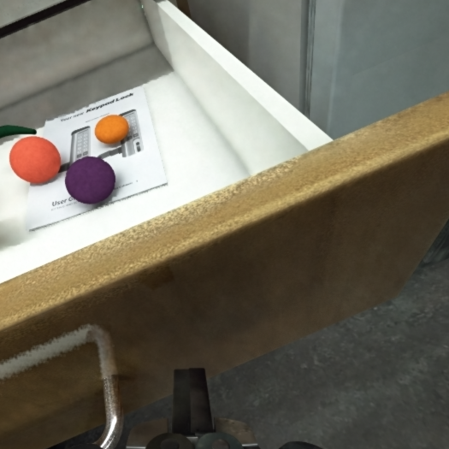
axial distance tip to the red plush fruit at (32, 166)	0.197 meters.
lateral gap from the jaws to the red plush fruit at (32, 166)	Left: 0.162 meters.
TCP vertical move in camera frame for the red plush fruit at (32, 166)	Up.
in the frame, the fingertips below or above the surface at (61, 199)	Below.
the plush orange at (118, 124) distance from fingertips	0.296 meters.
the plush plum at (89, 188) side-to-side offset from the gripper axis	Left: 0.091 meters.
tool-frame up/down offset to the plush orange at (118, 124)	Up: 0.180 meters.
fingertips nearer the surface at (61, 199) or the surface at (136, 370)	The surface at (136, 370).
